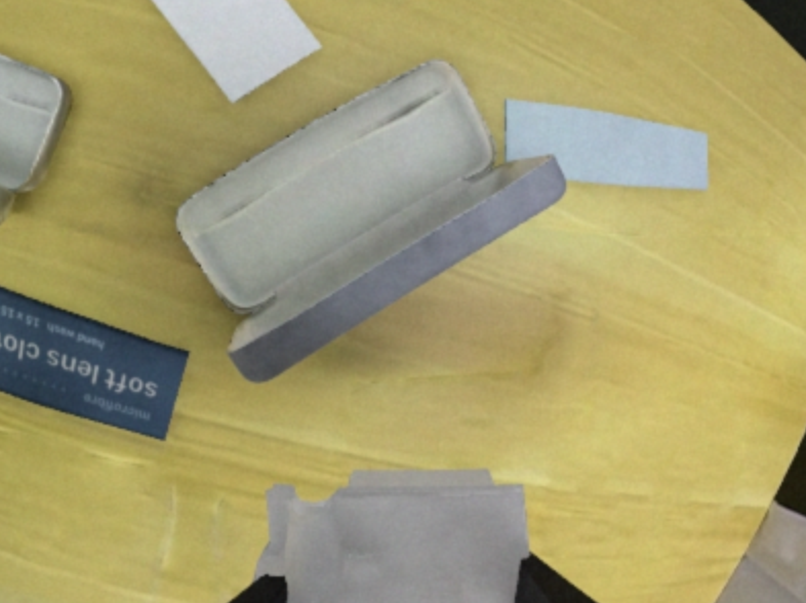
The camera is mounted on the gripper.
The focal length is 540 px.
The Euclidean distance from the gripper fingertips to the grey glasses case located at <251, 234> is 199 millimeters.
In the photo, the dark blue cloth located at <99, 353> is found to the left of the gripper.
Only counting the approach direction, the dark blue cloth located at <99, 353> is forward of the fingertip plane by 153 millimeters.
